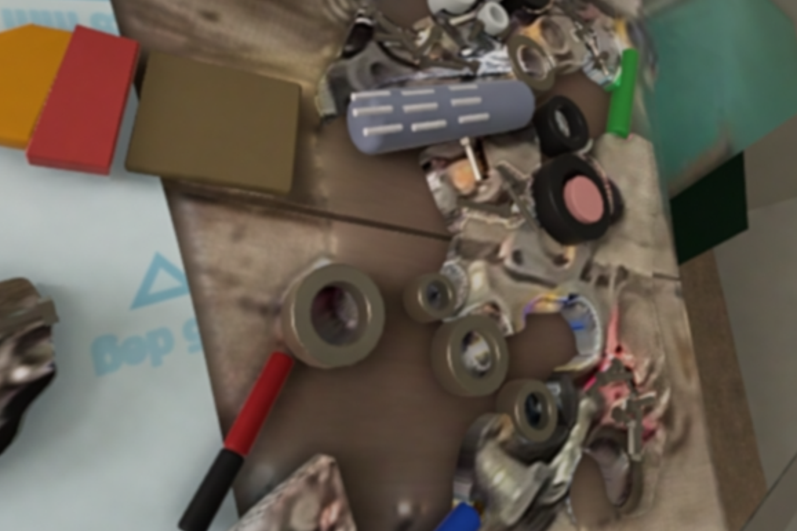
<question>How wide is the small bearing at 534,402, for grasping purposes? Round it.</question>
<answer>3 centimetres</answer>
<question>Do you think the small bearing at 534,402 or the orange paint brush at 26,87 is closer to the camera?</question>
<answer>the orange paint brush</answer>
